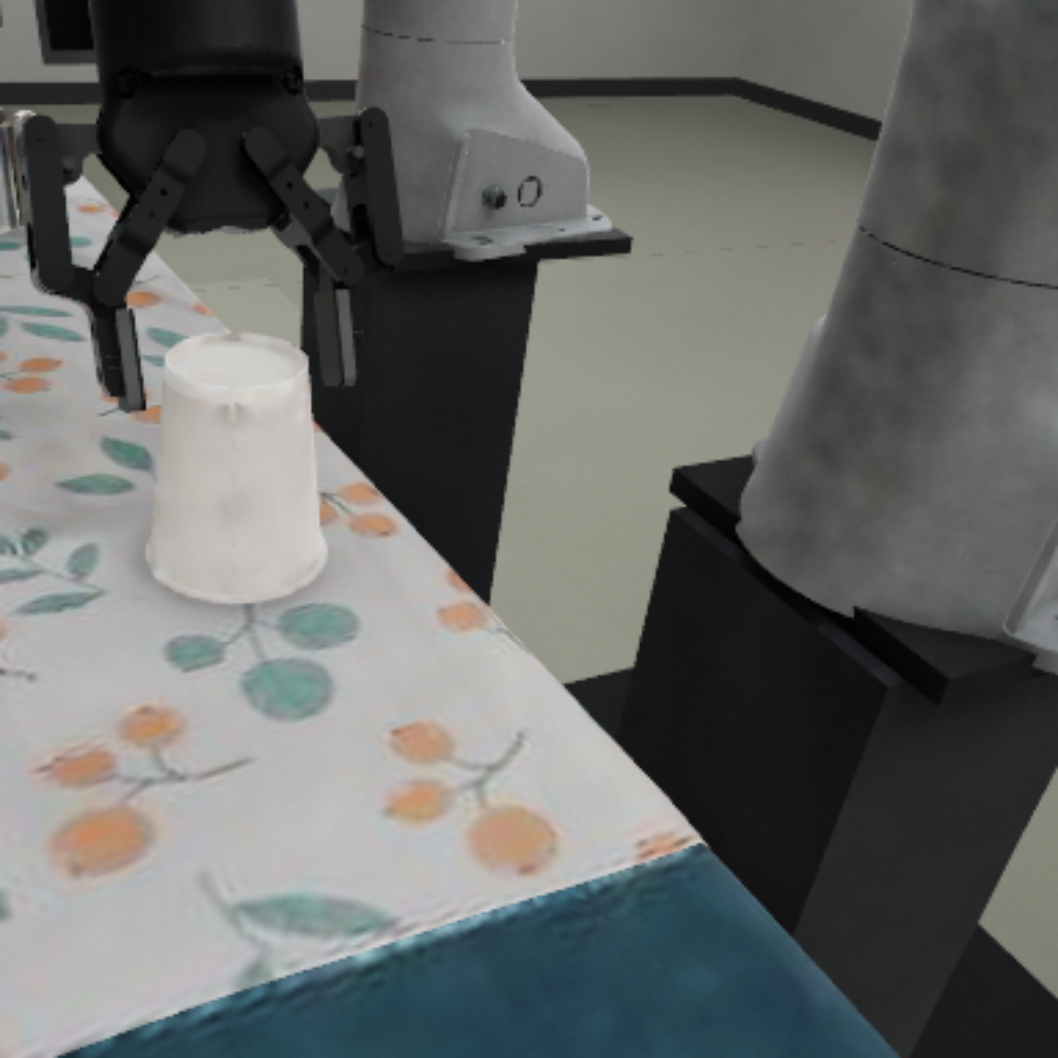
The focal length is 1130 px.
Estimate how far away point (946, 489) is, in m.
0.429
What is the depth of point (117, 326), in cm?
41.0
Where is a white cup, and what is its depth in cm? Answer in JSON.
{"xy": [254, 546], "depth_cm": 43.7}
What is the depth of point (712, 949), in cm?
32.2
